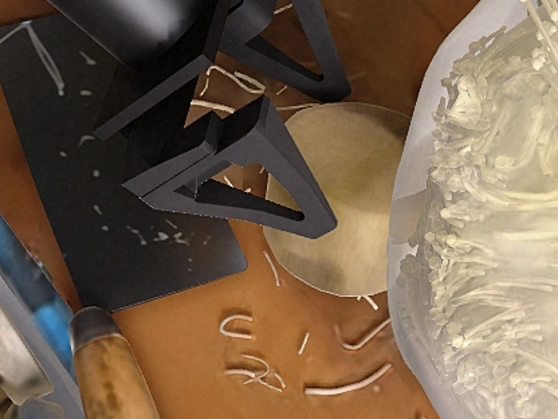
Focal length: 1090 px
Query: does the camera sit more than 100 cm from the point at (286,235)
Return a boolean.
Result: false
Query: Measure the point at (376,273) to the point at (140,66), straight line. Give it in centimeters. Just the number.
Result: 14.1
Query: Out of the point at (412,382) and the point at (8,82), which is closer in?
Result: point at (412,382)
